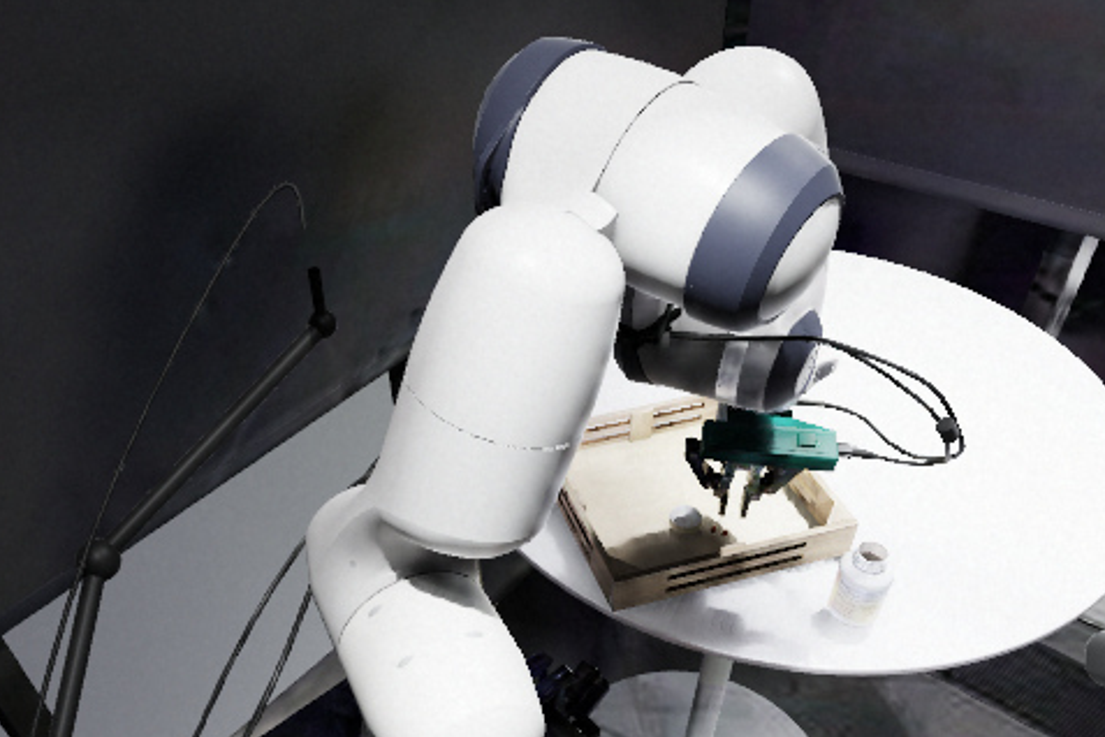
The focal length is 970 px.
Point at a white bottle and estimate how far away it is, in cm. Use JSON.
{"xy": [851, 585], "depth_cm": 103.3}
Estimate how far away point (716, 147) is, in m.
0.489
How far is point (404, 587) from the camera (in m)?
0.629
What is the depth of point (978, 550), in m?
1.144
